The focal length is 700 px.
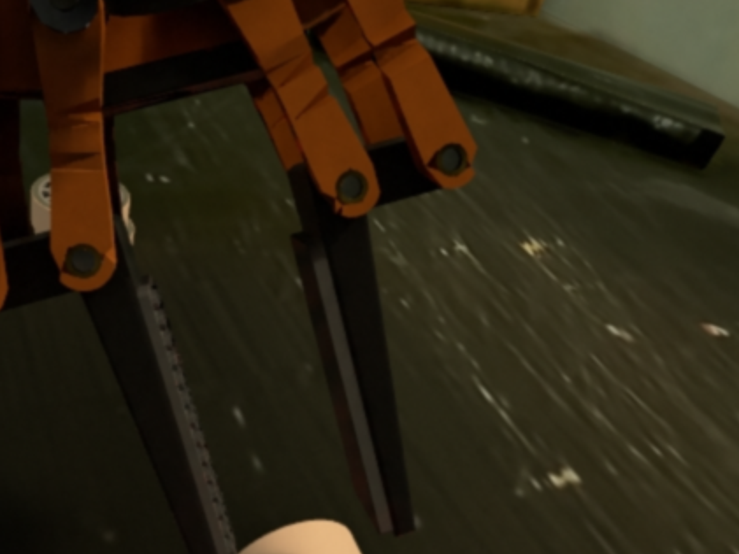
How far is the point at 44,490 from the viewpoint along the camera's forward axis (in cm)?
21.0

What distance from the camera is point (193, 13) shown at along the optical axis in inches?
4.58

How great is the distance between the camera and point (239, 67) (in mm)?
120

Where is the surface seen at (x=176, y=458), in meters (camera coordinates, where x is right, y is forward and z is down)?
(-0.037, 0.128, 0.034)

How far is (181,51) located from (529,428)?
236mm

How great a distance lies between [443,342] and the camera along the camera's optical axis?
34.0cm

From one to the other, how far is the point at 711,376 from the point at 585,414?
0.325 ft

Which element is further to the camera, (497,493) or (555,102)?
(555,102)

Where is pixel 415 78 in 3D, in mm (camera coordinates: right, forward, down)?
(7, 124, -35)

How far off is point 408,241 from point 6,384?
0.790 feet

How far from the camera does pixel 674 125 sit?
660 millimetres

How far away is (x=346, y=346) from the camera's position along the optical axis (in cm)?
13.5

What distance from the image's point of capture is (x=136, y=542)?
205 millimetres

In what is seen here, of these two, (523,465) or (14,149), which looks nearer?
(14,149)

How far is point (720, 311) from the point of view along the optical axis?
0.45m

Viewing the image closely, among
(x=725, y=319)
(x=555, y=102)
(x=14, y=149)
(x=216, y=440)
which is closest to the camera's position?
(x=14, y=149)

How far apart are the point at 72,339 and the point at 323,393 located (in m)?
0.10

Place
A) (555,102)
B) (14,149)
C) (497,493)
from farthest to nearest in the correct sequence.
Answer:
(555,102) → (497,493) → (14,149)

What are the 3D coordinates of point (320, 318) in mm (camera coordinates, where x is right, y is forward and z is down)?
(-10, 139, 8)

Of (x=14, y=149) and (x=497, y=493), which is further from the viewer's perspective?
(x=497, y=493)

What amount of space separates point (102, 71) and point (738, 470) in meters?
0.32

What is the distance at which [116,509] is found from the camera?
0.697 ft

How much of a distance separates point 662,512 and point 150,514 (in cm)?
19.8
